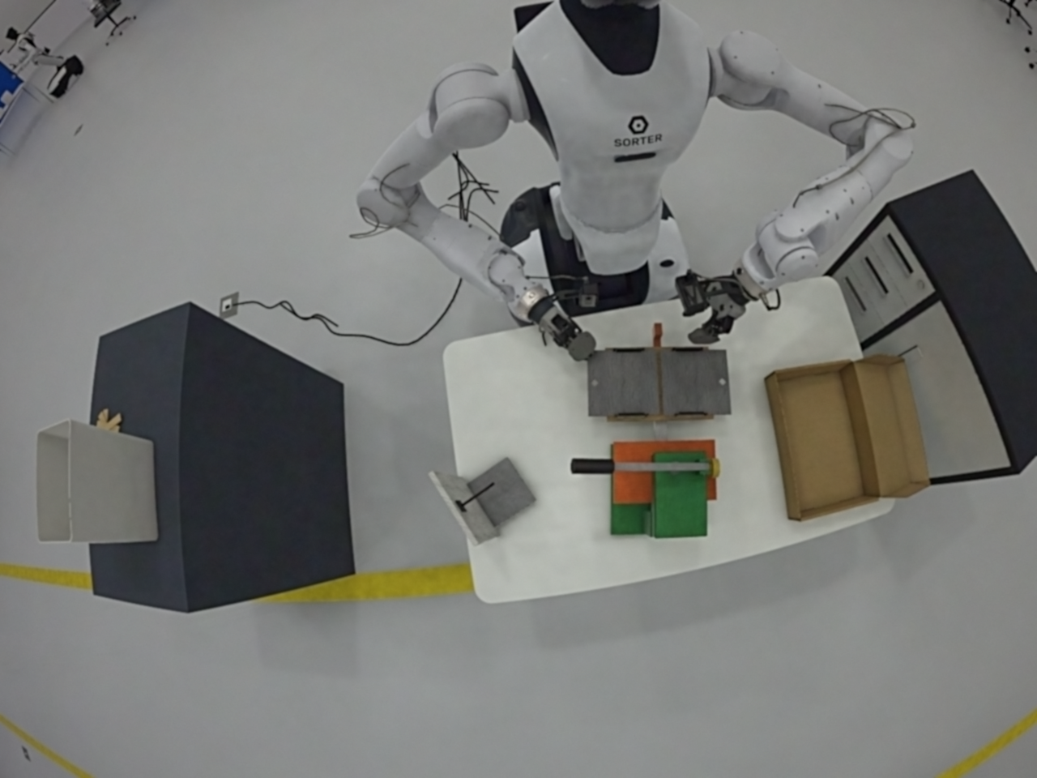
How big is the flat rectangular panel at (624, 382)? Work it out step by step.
Real size ≈ 14.2 cm
Endpoints: (587, 383), (657, 382)
Apparent size = √((657 − 587)² + (383 − 382)²) = 70 px
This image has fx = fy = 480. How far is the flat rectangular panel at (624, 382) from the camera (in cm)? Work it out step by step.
Distance = focal length × real size ÷ apparent size = 480 × 14.2 ÷ 70 = 97.4 cm
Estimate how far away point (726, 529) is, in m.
0.92
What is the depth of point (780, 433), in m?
0.92
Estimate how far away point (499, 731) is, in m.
1.47
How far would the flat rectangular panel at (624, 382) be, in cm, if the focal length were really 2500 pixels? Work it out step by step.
Distance = focal length × real size ÷ apparent size = 2500 × 14.2 ÷ 70 = 507.1 cm
